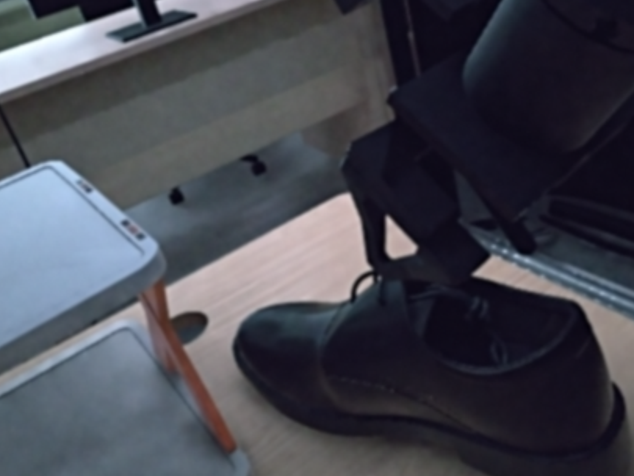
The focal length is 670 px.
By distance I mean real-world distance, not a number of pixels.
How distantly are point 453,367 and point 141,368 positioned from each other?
29.7 cm

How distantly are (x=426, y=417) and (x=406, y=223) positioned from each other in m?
0.203

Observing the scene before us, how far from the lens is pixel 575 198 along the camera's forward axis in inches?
73.08

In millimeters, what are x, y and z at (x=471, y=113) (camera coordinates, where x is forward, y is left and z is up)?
(250, -59, 48)

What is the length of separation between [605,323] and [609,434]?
139 mm

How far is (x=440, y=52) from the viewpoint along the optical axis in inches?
67.23

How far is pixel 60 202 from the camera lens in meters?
0.466

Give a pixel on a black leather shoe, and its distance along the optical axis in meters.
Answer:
[495,343], 0.396 meters

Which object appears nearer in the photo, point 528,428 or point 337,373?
point 528,428

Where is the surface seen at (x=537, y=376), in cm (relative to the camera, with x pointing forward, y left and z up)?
(34.5, -11.3, -7.0)

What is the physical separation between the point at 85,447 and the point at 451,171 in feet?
4.558

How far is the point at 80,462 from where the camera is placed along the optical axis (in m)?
0.488

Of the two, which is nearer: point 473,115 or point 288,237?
point 473,115

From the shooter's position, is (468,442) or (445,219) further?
(468,442)

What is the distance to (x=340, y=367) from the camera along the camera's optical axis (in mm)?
421

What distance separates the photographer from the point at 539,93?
0.739 ft

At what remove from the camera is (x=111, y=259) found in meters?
0.369

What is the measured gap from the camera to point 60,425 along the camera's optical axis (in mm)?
528
